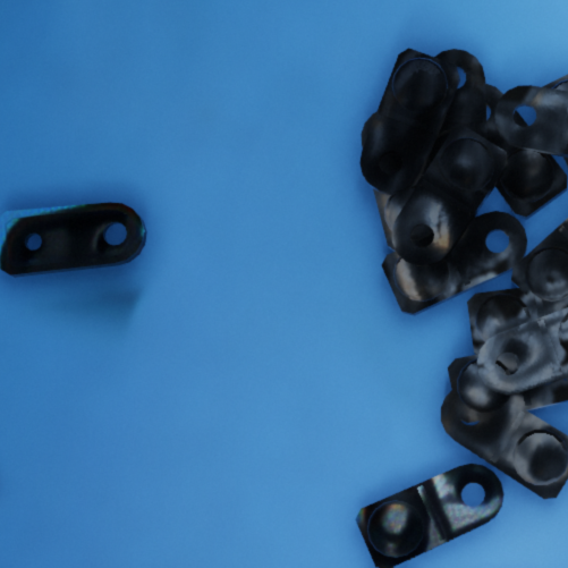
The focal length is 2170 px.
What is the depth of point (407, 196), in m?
0.649
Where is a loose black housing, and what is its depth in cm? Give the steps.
Pixel: (84, 246)
Edge pixels: (69, 205), (75, 270)
Apparent size = sqrt((75 - 69)^2 + (270 - 205)^2) = 65 px
Actual size ≈ 2.0 cm
Distance from the camera = focal length * actual size / apparent size = 2170 * 2.0 / 65 = 66.8 cm
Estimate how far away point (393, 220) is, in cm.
64.8
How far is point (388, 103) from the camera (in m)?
0.651
